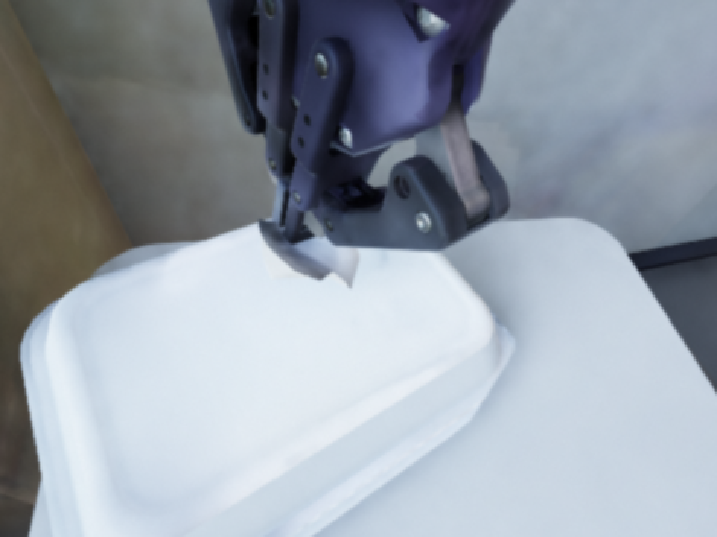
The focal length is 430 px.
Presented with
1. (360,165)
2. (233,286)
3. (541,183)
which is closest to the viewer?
(360,165)

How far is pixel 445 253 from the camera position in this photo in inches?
13.32

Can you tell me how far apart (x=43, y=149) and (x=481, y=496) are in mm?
431

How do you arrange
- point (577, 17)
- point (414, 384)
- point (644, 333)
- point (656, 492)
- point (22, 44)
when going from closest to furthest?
point (414, 384)
point (656, 492)
point (644, 333)
point (22, 44)
point (577, 17)

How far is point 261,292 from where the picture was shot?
22.4cm

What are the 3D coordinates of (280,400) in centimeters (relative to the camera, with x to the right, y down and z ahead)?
(-3.3, 5.6, 19.4)

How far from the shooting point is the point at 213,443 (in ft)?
0.599

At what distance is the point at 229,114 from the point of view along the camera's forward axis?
1.584 ft

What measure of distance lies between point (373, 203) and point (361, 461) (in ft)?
0.417

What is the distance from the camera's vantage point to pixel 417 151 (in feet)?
0.346

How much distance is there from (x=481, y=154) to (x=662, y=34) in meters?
0.627

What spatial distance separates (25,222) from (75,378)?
0.703 feet

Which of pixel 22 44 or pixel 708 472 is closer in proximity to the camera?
pixel 708 472

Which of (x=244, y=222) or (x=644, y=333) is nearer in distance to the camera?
(x=644, y=333)

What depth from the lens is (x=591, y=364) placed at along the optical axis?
29.2 centimetres

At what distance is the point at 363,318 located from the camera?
8.67 inches

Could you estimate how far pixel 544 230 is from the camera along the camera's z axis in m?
0.364

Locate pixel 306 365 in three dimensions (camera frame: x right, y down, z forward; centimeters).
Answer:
(-2.3, 4.4, 20.4)

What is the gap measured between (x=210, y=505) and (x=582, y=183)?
790 millimetres

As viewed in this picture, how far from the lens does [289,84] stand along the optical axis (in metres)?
0.125

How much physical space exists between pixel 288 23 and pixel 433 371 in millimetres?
158

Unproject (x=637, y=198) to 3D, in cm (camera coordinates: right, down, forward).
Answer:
(58.8, -14.9, 84.9)
